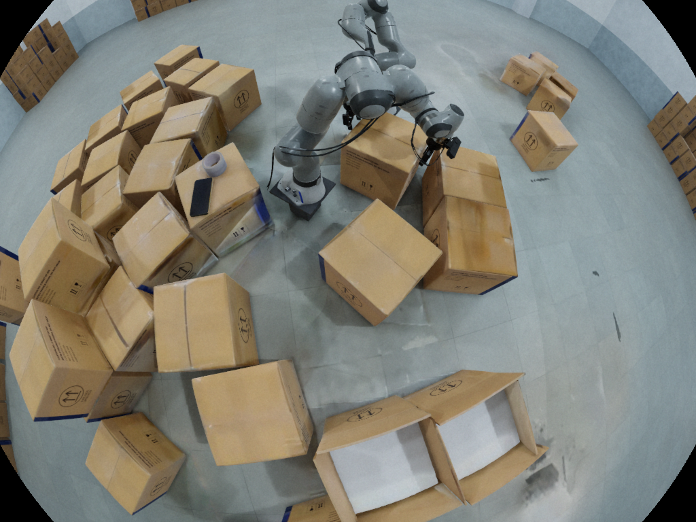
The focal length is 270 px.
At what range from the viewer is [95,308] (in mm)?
817

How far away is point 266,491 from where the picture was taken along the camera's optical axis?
886 millimetres

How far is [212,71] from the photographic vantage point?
138.5 cm

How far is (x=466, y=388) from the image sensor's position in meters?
0.823

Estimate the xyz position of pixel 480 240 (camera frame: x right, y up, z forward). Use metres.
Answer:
(0.540, 0.082, 1.010)

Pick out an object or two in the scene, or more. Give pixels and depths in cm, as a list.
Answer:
- brown box (230,230): 114.7 cm
- open box (480,387): 76.0 cm

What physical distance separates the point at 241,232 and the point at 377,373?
35.34 inches

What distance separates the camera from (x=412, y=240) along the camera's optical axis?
99.4cm

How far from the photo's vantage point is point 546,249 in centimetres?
138.3

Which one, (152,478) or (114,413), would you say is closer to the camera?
(152,478)

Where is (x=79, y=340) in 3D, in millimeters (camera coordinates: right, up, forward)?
(-1058, -315, 660)

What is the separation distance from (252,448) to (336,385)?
0.473m

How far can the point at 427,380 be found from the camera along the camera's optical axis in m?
1.111

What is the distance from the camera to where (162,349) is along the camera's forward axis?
2.609 ft

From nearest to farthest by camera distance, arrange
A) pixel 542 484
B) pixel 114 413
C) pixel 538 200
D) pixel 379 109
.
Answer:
pixel 379 109, pixel 114 413, pixel 542 484, pixel 538 200

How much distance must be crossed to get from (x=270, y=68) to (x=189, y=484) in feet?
9.637

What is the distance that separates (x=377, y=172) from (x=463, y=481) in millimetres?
1321

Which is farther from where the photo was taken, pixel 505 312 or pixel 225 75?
pixel 225 75
